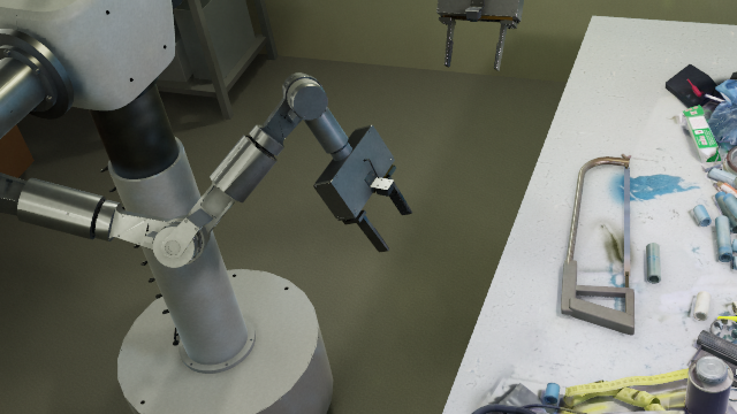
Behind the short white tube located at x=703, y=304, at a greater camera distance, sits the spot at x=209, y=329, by 0.6 m.
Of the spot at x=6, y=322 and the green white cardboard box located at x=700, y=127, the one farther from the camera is the spot at x=6, y=322.
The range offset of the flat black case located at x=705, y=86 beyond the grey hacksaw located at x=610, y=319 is 0.4 m.
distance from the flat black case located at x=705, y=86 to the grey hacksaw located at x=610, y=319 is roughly 0.7 m
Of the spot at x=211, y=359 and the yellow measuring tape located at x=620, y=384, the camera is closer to the yellow measuring tape located at x=620, y=384.
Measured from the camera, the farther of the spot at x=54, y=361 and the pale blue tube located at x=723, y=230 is the spot at x=54, y=361.
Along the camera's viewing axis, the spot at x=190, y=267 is 2.1 m out.
